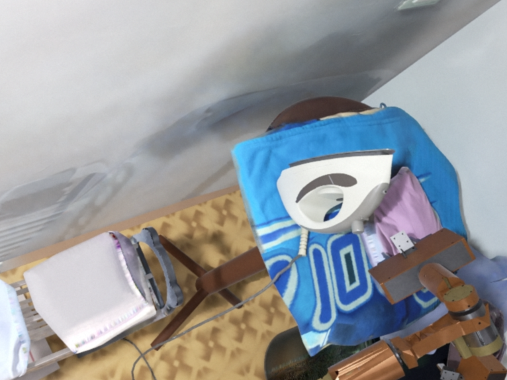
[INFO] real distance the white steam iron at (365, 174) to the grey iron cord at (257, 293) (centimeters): 30.1
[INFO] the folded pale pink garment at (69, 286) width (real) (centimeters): 22.5
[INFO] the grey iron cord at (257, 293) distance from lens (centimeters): 107.7
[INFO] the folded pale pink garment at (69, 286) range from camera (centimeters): 108.6
